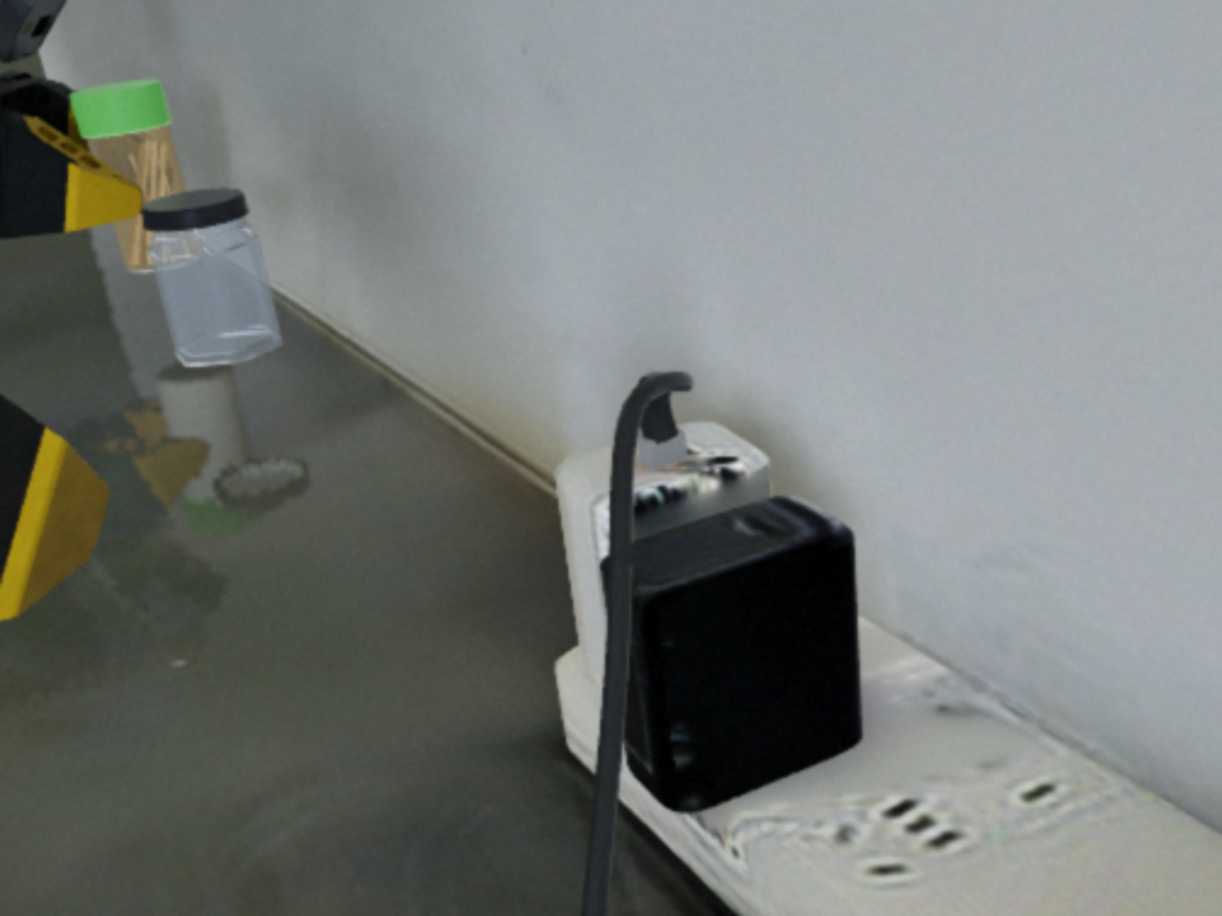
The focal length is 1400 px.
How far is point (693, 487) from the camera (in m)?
0.306
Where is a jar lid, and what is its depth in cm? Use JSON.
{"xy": [183, 217], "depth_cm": 66.0}
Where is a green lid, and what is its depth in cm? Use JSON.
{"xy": [110, 100], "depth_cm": 71.0}
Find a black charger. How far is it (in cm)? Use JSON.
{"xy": [776, 603], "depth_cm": 27.7}
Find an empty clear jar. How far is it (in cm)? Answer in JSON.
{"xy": [219, 314], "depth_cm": 68.0}
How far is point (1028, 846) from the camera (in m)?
0.271
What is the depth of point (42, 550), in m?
0.252
